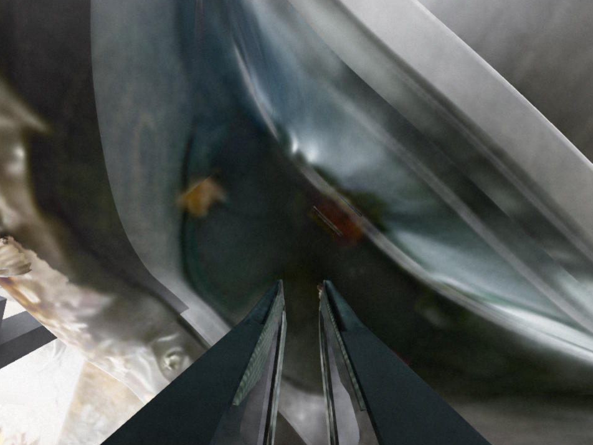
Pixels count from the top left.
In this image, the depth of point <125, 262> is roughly 97 mm.
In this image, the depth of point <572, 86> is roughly 88 mm.
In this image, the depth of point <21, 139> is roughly 66 mm.
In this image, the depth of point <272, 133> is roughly 113 mm.
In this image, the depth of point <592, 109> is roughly 88 mm.
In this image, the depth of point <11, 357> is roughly 254 mm.
